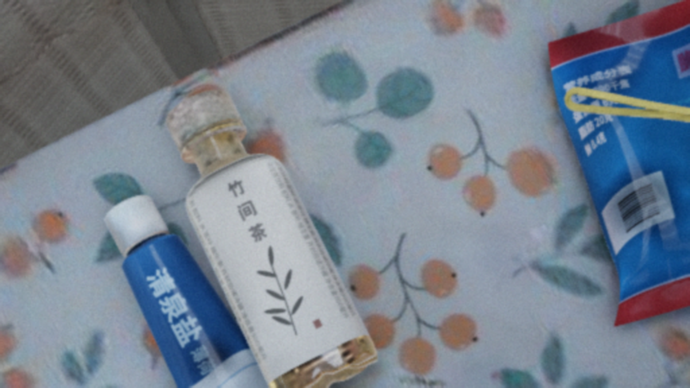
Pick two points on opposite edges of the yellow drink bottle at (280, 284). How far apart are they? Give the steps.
Real size ≈ 16.0 cm
Endpoints: (203, 130), (330, 383)
Apparent size = √((330 - 203)² + (383 - 130)²) = 283 px
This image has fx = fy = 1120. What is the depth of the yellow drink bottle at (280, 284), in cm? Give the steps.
Distance = focal length × real size / apparent size = 1120 × 16.0 / 283 = 63.3 cm
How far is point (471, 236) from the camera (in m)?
0.659
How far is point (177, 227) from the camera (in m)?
0.674
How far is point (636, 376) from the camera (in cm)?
63.2
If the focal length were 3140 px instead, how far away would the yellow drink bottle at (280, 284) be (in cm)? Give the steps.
Distance = focal length × real size / apparent size = 3140 × 16.0 / 283 = 177.5 cm
